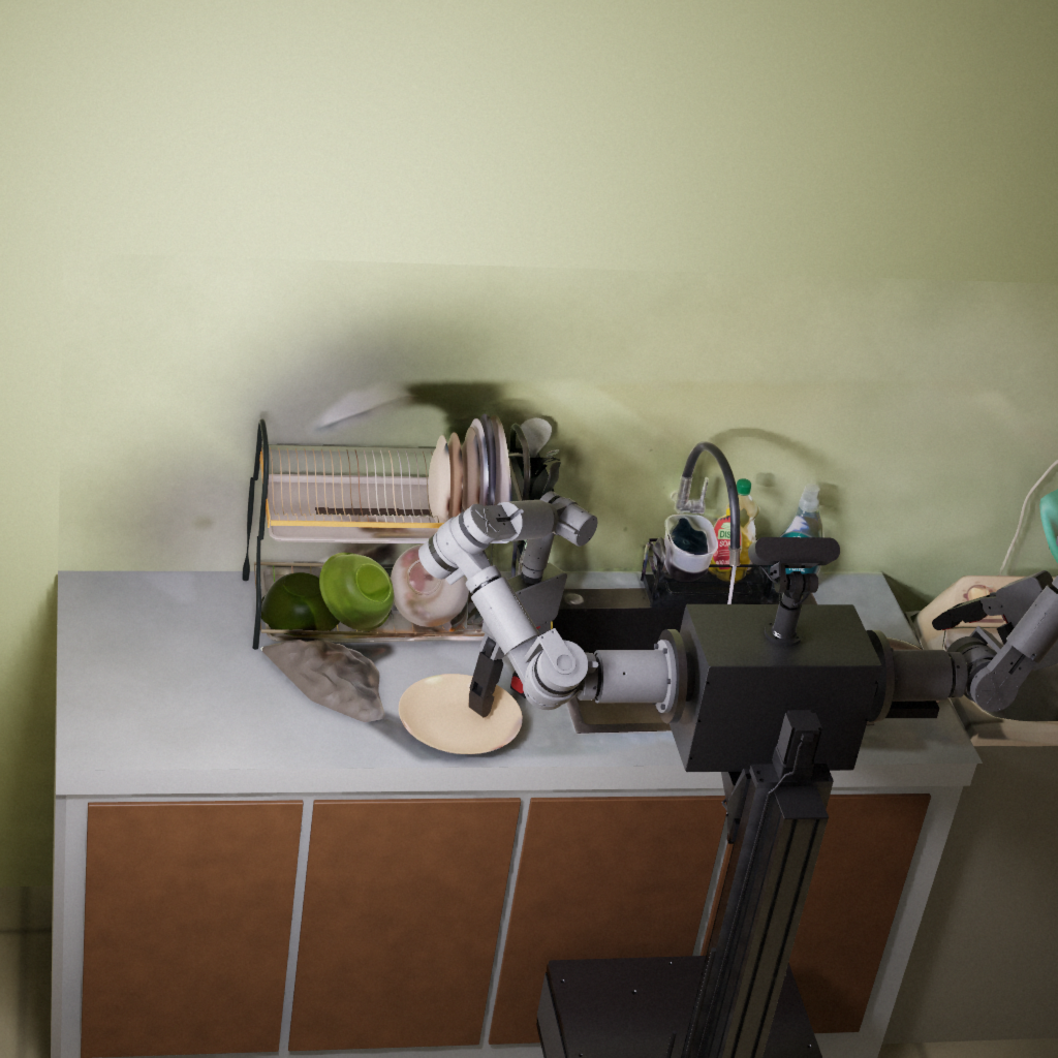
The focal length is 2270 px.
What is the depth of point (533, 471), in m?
4.663
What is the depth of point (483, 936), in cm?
467.1
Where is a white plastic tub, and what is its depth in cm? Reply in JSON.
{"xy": [691, 568], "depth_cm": 482.0}
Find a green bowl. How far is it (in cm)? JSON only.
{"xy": [361, 578], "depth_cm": 455.9}
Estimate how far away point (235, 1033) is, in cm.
471.9
